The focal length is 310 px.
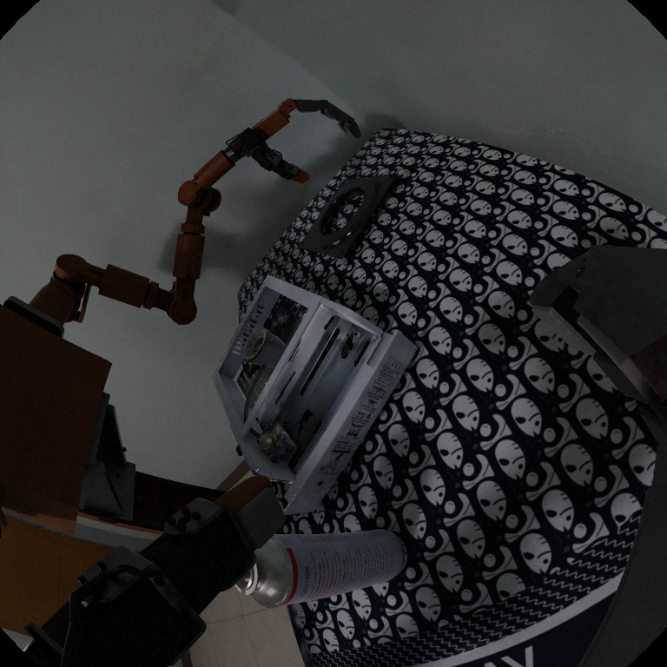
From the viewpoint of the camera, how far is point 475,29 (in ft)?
0.788

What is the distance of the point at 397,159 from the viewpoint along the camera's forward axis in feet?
2.005

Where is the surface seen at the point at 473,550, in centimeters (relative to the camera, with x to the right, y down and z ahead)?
(13.3, 20.5, 21.7)

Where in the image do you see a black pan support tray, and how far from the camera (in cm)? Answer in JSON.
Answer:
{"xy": [371, 190], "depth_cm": 56.5}

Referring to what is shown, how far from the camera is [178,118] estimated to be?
2.281 ft

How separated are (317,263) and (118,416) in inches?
52.11

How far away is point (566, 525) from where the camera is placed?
6.66 inches

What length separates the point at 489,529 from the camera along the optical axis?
218 millimetres

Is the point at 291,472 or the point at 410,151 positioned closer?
the point at 291,472

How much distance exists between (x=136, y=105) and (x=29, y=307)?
690 mm

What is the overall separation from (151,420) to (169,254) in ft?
2.915

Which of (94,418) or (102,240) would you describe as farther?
(102,240)

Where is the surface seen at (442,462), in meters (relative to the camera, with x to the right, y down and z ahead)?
(0.114, 0.135, 0.287)

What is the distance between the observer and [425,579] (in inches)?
9.13

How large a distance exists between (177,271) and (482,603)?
81.1cm

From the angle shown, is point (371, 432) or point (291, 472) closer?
point (371, 432)

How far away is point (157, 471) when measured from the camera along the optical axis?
5.104 feet

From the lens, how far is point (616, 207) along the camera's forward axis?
22.6 centimetres

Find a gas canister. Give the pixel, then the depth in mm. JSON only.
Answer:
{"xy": [375, 555], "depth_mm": 236}

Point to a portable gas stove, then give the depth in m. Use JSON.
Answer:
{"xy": [331, 390], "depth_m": 0.436}
